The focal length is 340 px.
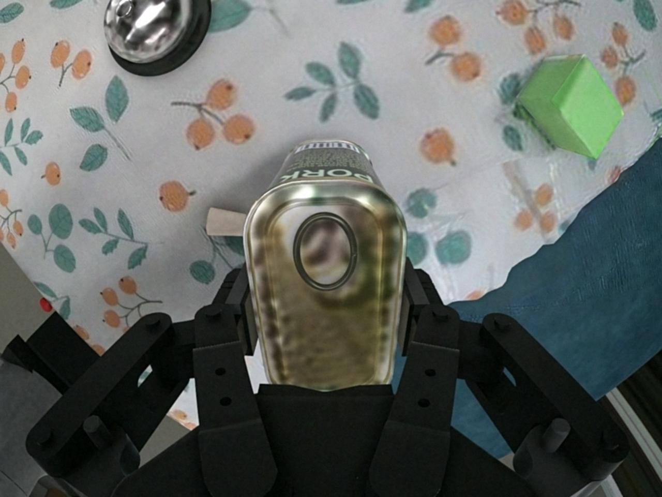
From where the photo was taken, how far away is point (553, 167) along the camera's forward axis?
0.23 m

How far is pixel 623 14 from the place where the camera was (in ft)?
0.56

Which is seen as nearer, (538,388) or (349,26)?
(538,388)

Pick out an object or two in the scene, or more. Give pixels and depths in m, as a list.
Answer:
- beige cork [223,224]: 0.232 m
- green cube [547,93]: 0.173 m
- meat can [308,215]: 0.104 m

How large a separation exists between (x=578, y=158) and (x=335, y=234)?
24.6 centimetres

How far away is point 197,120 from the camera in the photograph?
0.715 ft

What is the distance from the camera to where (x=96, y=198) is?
0.24 m

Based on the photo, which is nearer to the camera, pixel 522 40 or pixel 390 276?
pixel 390 276

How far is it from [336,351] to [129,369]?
2.99 inches

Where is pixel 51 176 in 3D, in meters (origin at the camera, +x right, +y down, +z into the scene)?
(-0.246, -0.064, 0.229)

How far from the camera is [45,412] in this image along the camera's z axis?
0.29 m

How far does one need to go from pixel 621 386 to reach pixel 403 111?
2.904ft

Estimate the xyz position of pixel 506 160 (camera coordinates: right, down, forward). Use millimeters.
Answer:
(132, -66, 230)

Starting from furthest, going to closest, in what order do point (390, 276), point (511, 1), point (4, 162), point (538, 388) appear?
point (4, 162), point (511, 1), point (390, 276), point (538, 388)

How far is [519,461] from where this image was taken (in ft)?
0.20

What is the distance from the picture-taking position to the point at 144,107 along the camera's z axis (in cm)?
21.1

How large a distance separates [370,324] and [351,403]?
0.175ft

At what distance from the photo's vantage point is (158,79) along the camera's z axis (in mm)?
204
